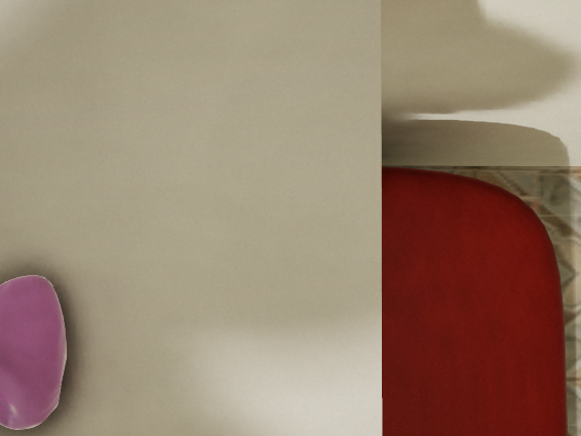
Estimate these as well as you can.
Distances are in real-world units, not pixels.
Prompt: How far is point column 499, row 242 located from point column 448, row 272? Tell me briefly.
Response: Close to 5.9cm.

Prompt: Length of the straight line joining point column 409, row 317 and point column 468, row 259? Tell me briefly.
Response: Around 7.9cm, point to point.

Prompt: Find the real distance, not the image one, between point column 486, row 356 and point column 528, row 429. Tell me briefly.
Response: Estimated: 7.9cm.

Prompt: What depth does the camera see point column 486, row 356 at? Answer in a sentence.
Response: I'd say 64.9cm.

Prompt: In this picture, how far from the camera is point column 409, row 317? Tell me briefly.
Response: Somewhere near 64.5cm.

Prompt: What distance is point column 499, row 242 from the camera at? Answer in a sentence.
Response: It's roughly 66.1cm from the lens.

